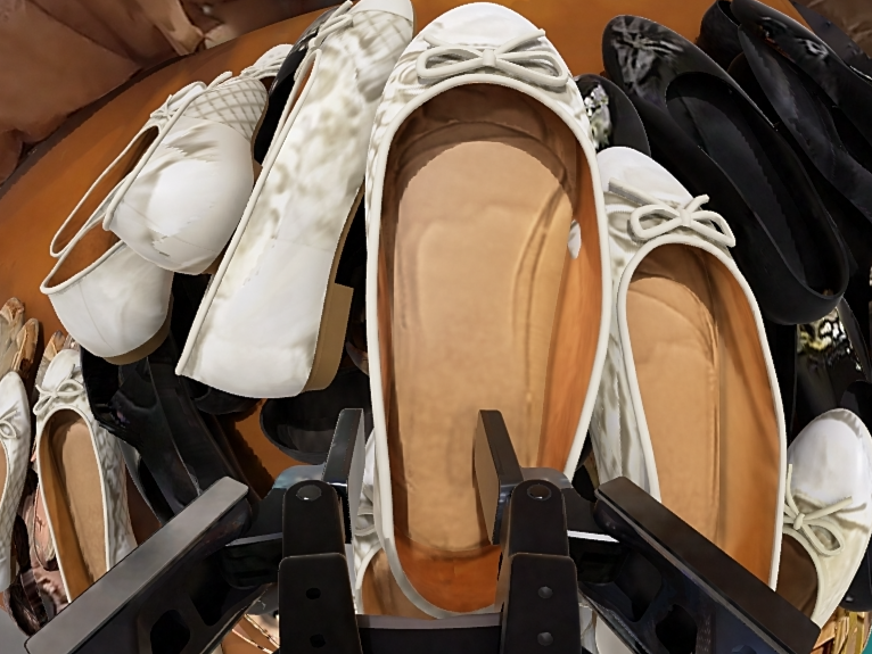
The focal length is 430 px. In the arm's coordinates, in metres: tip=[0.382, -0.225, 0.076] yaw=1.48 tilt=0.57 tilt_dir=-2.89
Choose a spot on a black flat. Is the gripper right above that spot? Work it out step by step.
Black flat: at (779, 26)
Where the gripper would land: (433, 430)
Error right in the picture ≈ 0.230 m
Error up in the picture ≈ 0.231 m
Picture right, in the arm's axes = (cos(yaw), sin(yaw)) = (cos(1.48), sin(1.48)) = (0.091, 0.996)
Picture up, in the arm's axes = (-sin(yaw), cos(yaw)) = (-0.996, 0.091)
Move = error right × picture right + error up × picture up = 0.230 × (0.091, 0.996) + 0.231 × (-0.996, 0.091) = (-0.209, 0.250) m
Goal = tip + move = (0.382, -0.225) + (-0.209, 0.250) = (0.173, 0.025) m
Distance to move = √((-0.209)² + 0.250²) = 0.326 m
Lined up (within 0.02 m)? 0.326 ≥ 0.02, so no
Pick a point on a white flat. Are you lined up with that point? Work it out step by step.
White flat: at (198, 175)
Where the gripper would land: (433, 430)
Error right in the picture ≈ -0.085 m
Error up in the picture ≈ 0.097 m
Picture right, in the arm's axes = (cos(yaw), sin(yaw)) = (cos(1.48), sin(1.48)) = (0.091, 0.996)
Picture up, in the arm's axes = (-sin(yaw), cos(yaw)) = (-0.996, 0.091)
Move = error right × picture right + error up × picture up = -0.085 × (0.091, 0.996) + 0.097 × (-0.996, 0.091) = (-0.104, -0.076) m
Goal = tip + move = (0.382, -0.225) + (-0.104, -0.076) = (0.278, -0.301) m
Distance to move = √((-0.104)² + (-0.076)²) = 0.129 m
Lined up (within 0.02 m)? 0.129 ≥ 0.02, so no
